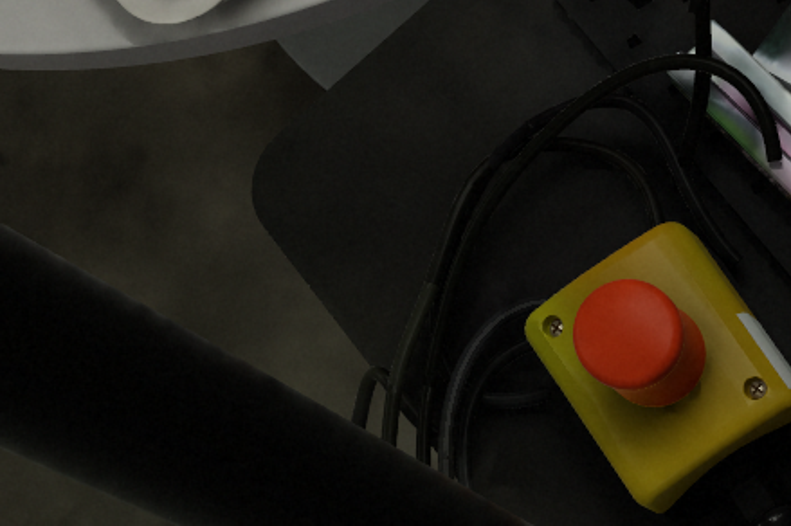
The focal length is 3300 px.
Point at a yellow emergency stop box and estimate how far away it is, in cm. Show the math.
Position in the image: (611, 328)
Opposite edges: (589, 295), (688, 394)
Apparent size = sqrt((688 - 589)**2 + (394 - 295)**2) = 140 px
True size ~ 5.0 cm
Distance from the camera = focal length * true size / apparent size = 3300 * 5.0 / 140 = 117.9 cm
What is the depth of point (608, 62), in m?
1.229
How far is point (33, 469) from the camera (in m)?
2.263
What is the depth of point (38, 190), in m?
2.327
